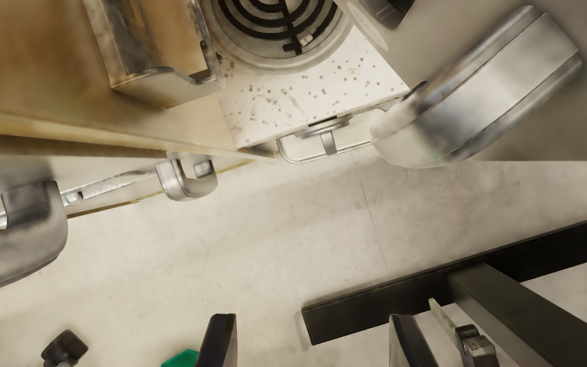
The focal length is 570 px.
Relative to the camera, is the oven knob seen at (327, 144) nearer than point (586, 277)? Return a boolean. true
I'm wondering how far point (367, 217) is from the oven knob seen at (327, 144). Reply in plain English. approx 0.553 m
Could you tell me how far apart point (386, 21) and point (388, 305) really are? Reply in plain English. ~0.876 m
